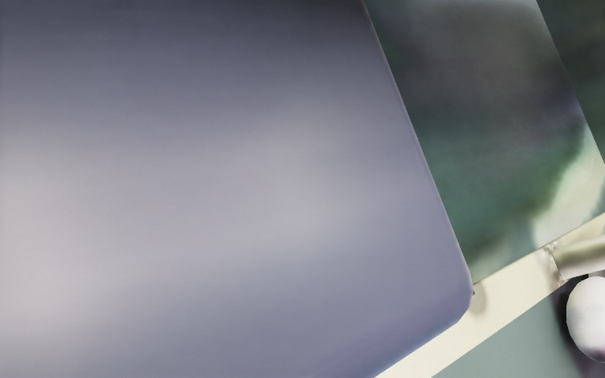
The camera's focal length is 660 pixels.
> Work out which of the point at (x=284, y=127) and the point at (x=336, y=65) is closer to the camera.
the point at (x=284, y=127)
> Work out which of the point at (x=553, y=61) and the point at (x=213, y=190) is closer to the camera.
the point at (x=213, y=190)
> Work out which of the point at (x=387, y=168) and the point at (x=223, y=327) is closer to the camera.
the point at (x=223, y=327)
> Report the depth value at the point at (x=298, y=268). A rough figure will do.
around 13cm
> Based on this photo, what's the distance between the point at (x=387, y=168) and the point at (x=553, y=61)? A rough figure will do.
around 82cm
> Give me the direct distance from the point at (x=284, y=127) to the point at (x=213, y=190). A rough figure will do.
around 3cm
